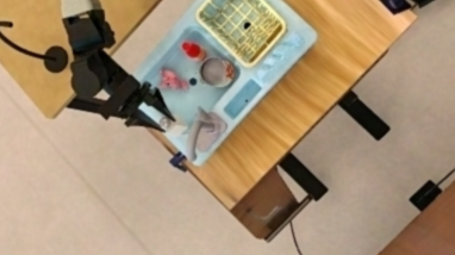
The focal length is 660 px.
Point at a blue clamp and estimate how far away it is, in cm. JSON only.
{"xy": [394, 5], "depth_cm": 140.1}
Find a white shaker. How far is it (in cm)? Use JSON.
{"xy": [169, 125], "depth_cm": 134.1}
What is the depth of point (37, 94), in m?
1.762
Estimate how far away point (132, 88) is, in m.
1.197
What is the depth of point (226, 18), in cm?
151.4
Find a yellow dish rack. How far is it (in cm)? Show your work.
Pixel: (263, 51)
Endpoints: (220, 42), (263, 0)
Size in the image = √((263 − 220)² + (42 − 0)²) = 60 px
Actual size ≈ 13.0 cm
Depth = focal length × actual size / size in the image = 660 × 13.0 / 60 = 143.0 cm
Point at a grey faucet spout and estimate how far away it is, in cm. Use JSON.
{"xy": [194, 130], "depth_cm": 132.3}
